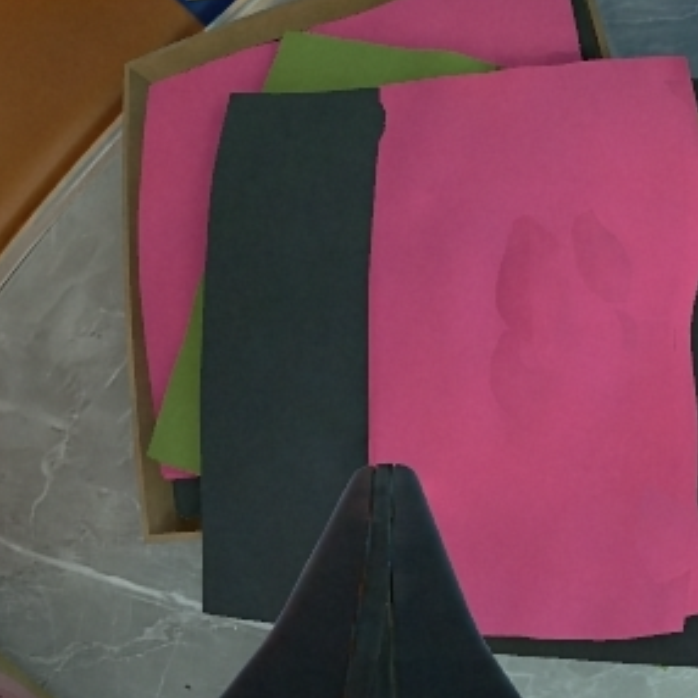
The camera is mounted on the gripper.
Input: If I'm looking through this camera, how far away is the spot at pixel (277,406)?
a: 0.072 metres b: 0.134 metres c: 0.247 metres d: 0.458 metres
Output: c
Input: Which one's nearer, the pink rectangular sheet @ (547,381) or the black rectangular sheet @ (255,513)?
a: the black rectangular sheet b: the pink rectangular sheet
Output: b
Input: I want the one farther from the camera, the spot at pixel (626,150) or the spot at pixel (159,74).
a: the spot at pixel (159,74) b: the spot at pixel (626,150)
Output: a
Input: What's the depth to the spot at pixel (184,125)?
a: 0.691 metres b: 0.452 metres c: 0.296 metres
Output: c
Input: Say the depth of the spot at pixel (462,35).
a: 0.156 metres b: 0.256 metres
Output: b
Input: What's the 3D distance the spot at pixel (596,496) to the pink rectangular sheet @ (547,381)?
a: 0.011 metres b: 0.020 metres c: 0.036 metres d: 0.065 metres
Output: c
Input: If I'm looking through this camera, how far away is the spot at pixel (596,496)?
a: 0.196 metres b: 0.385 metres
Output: a
